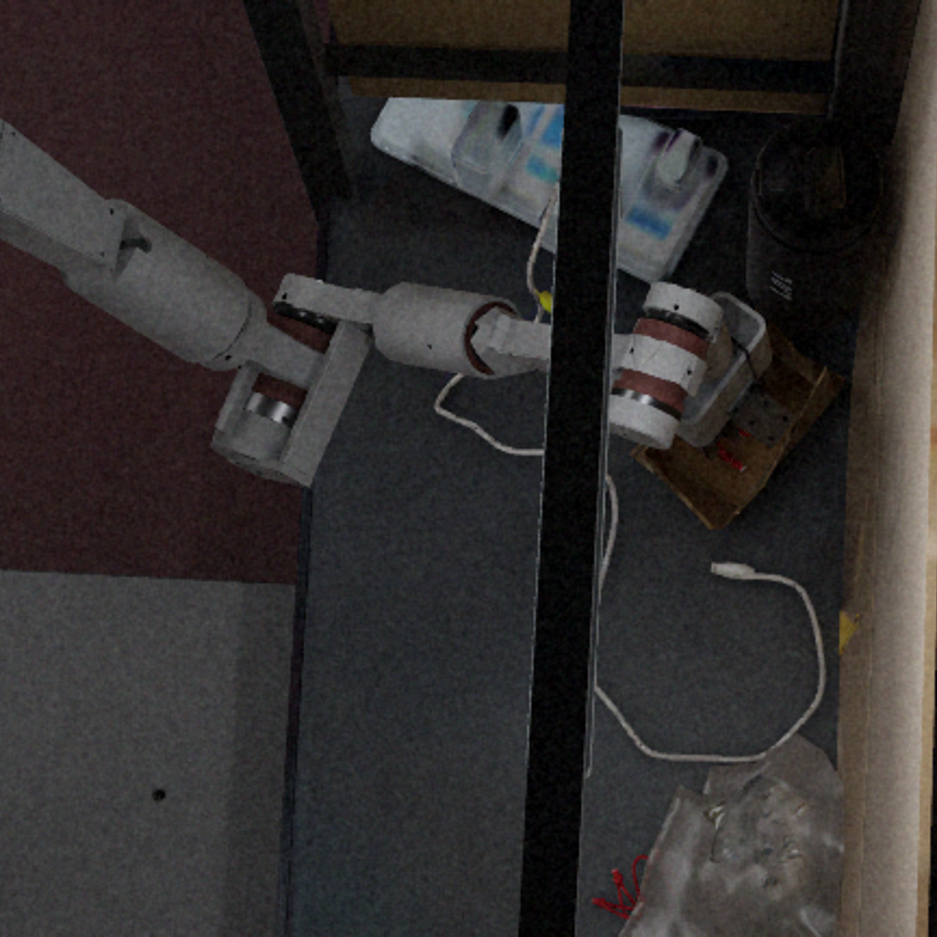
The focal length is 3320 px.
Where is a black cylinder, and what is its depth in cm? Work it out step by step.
Location: (820, 285)
Opposite edges: (746, 253), (867, 265)
Span in the image = sqrt((867 - 746)**2 + (265 - 253)**2) = 122 px
Actual span ~ 8.6 cm
Depth = focal length * actual span / span in the image = 3320 * 8.6 / 122 = 234.0 cm
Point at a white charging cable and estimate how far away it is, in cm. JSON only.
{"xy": [740, 569], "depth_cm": 241.1}
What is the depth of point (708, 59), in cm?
227.5
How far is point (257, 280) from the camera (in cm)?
327.8
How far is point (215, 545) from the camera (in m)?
3.217
